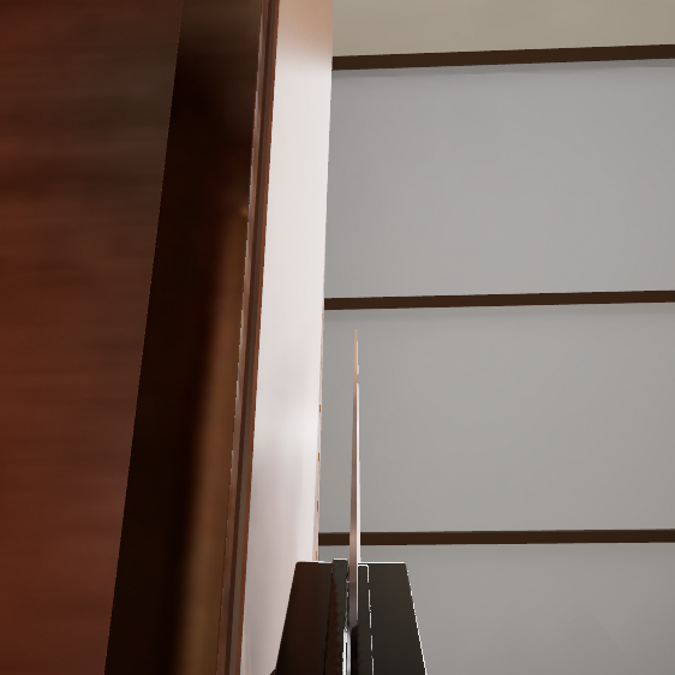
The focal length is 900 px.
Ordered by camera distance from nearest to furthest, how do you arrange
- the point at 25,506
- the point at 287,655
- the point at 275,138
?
the point at 287,655 < the point at 275,138 < the point at 25,506

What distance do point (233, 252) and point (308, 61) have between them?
11.9cm

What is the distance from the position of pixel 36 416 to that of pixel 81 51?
191mm

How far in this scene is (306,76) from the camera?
26.6cm

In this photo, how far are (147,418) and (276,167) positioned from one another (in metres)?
0.066

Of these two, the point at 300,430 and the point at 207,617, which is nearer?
the point at 207,617

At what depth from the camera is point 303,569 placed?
10.9cm

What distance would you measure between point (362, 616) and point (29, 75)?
40.6 centimetres

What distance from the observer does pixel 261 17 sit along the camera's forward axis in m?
0.199

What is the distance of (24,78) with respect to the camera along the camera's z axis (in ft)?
1.432

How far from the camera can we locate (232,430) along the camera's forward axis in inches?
6.16

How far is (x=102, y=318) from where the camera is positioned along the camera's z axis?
0.375 m

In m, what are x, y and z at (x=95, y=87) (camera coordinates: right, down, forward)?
(-0.115, -0.119, 0.431)

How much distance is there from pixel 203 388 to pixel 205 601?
1.47 inches

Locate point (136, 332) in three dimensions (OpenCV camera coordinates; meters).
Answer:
(-0.083, -0.002, 0.371)

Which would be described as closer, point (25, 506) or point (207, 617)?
point (207, 617)

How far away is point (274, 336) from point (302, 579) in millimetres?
86

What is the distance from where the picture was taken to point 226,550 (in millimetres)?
149

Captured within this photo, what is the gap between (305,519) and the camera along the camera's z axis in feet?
0.792

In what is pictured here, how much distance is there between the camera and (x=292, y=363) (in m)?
0.217

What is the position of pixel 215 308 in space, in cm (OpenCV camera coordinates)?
(-2.3, -0.5, 16.7)

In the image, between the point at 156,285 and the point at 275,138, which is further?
the point at 275,138

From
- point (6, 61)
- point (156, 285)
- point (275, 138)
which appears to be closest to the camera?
point (156, 285)
